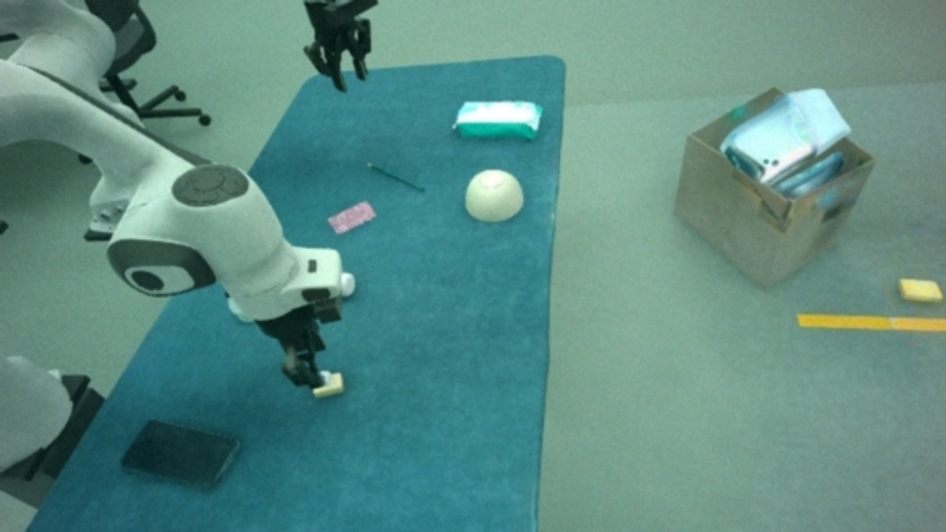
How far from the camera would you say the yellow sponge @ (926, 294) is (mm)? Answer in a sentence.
The yellow sponge @ (926, 294) appears at a camera distance of 1656 millimetres.
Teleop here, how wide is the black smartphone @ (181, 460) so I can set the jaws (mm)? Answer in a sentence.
The width across the black smartphone @ (181, 460) works out to 78 millimetres.
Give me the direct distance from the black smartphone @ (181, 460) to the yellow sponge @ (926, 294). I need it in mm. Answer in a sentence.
Measured point to point, the black smartphone @ (181, 460) and the yellow sponge @ (926, 294) are 1939 millimetres apart.
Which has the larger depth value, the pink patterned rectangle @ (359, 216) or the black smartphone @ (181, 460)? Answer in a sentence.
Depth comparison of the pink patterned rectangle @ (359, 216) and the black smartphone @ (181, 460): the farther is the pink patterned rectangle.
